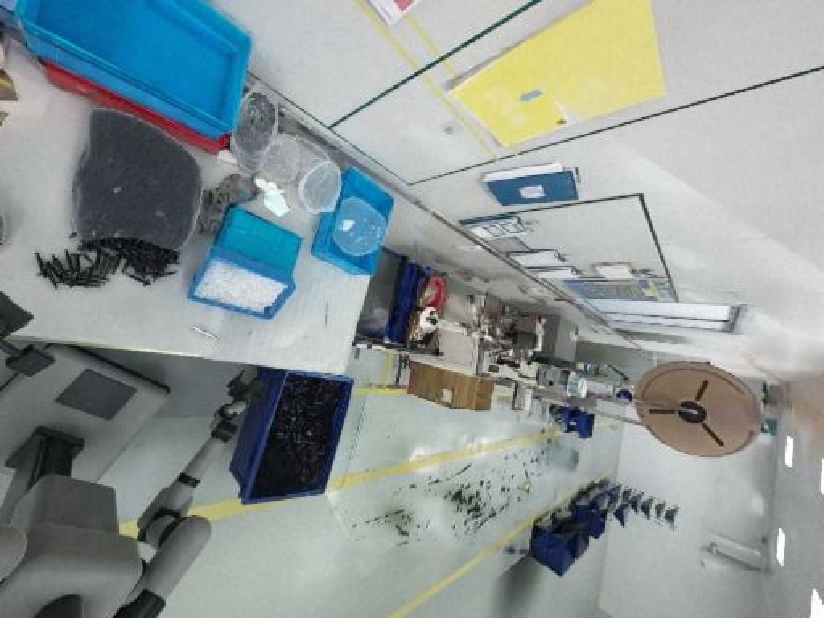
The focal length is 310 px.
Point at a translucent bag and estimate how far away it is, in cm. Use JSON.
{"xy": [353, 224], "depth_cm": 120.6}
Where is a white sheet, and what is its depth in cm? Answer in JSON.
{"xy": [269, 200], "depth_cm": 105.9}
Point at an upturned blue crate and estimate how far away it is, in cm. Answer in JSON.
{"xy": [240, 229], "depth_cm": 94.4}
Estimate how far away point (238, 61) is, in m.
0.822
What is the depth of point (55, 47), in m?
0.588
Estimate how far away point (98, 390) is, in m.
1.319
